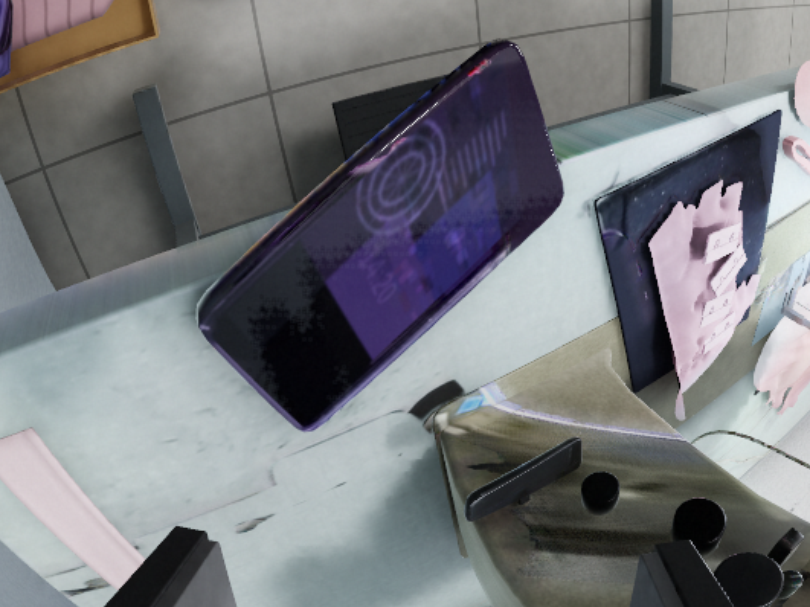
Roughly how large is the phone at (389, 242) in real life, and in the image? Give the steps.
Actual size ~ 15.6 cm
Edge pixels: (242, 376), (539, 106)
Apparent size = sqrt((539 - 242)**2 + (376 - 106)**2) = 401 px
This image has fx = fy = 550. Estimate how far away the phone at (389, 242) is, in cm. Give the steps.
Distance from the camera = focal length * actual size / apparent size = 550 * 15.6 / 401 = 21.4 cm
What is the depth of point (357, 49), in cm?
92.5
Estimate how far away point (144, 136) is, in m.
0.756
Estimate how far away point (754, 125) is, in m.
0.310
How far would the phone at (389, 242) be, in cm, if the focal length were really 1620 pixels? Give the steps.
Distance from the camera = focal length * actual size / apparent size = 1620 * 15.6 / 401 = 63.0 cm
